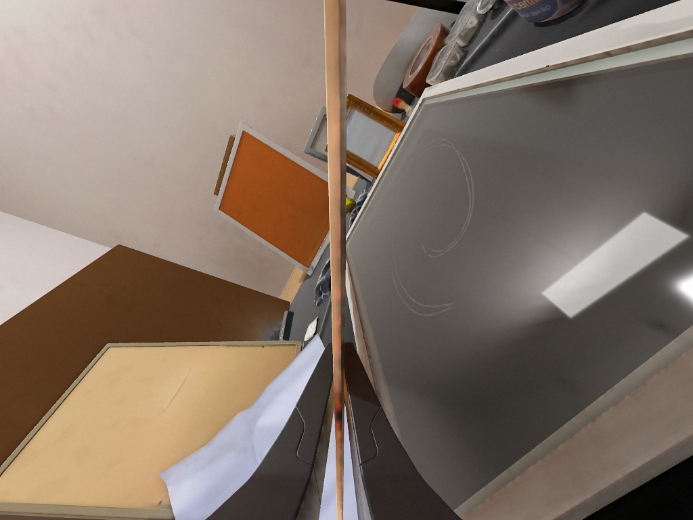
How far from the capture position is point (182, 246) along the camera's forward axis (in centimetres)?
157.6

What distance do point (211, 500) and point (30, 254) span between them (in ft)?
5.46

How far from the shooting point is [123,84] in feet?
3.67

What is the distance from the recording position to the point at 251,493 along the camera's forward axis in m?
0.07

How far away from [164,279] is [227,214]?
1.176ft

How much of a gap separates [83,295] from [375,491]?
1167mm

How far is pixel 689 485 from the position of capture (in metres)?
0.12

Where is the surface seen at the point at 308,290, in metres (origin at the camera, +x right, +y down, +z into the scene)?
(-0.148, 0.119, 1.018)

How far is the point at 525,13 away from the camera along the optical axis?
32.3cm

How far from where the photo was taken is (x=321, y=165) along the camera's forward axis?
4.364 ft

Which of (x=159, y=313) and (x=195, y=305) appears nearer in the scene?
(x=159, y=313)

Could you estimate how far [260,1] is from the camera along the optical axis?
98.3cm

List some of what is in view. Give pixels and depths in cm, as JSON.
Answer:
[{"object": "crumpled dark sheet", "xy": [323, 285], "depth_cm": 77.2}, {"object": "pale wooden board", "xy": [336, 119], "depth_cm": 5.7}]

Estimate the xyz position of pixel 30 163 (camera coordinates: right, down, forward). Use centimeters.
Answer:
(-154.2, -47.1, 128.6)

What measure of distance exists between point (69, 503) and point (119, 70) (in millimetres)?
1437

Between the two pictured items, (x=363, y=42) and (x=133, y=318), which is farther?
(x=363, y=42)

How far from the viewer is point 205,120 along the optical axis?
1.20 m

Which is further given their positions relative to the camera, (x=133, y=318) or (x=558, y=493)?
(x=133, y=318)
